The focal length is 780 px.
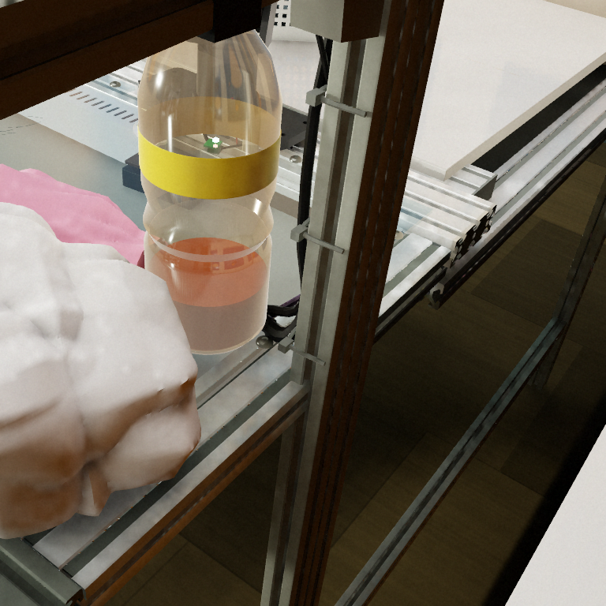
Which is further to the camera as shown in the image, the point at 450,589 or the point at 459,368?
the point at 459,368

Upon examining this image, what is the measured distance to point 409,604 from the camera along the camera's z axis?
126.9cm

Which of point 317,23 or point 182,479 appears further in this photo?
point 182,479

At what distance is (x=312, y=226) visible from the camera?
17.95 inches

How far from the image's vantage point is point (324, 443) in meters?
0.58

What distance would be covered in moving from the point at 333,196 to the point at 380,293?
0.10 meters

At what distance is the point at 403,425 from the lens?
5.202ft

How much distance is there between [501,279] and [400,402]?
22.80 inches

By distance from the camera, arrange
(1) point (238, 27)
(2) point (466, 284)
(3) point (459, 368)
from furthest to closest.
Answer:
(2) point (466, 284) → (3) point (459, 368) → (1) point (238, 27)

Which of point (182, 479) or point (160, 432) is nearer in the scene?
point (160, 432)

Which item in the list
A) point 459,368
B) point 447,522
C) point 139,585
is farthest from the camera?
point 459,368

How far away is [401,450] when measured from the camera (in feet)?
5.03

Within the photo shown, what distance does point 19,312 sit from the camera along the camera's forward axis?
0.40 meters

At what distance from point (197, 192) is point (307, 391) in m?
0.17

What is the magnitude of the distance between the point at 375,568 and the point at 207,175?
811 mm

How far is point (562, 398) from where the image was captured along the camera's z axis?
5.583 ft

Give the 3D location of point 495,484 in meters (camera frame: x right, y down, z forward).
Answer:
(0.370, 0.349, 1.487)

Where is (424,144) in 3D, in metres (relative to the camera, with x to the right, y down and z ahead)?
(0.131, -0.171, 0.837)

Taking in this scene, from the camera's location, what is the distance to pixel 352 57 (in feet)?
1.30

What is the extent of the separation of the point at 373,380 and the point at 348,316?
1.20 meters

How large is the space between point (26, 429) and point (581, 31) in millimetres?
1141

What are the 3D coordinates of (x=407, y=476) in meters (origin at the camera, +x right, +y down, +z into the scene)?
(0.200, 0.331, 1.481)

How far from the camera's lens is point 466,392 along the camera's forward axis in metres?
1.68
